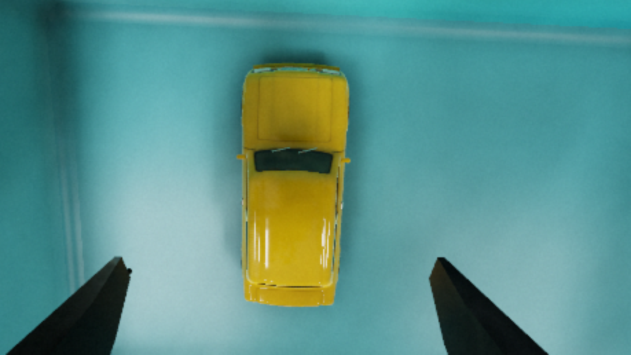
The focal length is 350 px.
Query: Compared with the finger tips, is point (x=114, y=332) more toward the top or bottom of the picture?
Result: Bottom.
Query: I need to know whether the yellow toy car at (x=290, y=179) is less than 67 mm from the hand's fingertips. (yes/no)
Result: Yes.
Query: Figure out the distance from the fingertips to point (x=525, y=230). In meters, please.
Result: 0.136
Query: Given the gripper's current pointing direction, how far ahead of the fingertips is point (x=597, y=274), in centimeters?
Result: 4.3
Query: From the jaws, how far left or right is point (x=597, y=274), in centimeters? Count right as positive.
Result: 15.4
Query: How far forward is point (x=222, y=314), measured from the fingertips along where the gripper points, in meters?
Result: 0.039
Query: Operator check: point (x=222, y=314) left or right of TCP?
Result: left
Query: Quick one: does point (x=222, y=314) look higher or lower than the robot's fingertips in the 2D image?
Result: Lower.
